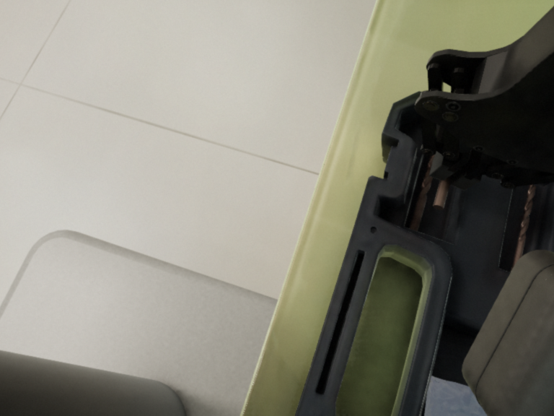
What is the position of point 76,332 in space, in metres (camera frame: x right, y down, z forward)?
(-0.307, 0.191, 0.781)

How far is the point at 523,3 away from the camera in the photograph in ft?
1.284

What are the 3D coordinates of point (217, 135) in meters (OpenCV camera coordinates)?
(-0.140, -0.170, 1.198)

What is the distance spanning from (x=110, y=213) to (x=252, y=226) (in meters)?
0.316

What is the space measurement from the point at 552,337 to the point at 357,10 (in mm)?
1341

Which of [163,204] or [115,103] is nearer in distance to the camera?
[163,204]

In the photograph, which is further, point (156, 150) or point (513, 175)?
point (156, 150)

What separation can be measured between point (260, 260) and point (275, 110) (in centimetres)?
37.0

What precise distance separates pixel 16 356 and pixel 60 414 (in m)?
0.049

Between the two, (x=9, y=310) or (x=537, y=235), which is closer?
(x=537, y=235)

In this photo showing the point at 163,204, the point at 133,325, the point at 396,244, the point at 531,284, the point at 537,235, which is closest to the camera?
the point at 531,284

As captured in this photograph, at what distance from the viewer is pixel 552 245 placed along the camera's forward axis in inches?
11.57

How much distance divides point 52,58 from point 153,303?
0.799 metres

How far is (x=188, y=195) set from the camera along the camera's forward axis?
1.144m

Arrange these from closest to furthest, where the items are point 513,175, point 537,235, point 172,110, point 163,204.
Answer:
point 513,175
point 537,235
point 163,204
point 172,110

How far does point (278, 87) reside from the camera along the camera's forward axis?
1.246 m

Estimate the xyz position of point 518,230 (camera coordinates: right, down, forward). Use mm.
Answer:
(146, 13, 312)

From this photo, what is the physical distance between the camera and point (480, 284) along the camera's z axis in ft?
0.921

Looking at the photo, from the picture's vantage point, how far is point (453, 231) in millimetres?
299

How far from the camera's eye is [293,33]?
1.304 m

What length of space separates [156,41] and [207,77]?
173 millimetres

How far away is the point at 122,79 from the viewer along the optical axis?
1.252 m

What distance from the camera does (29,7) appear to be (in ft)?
4.367
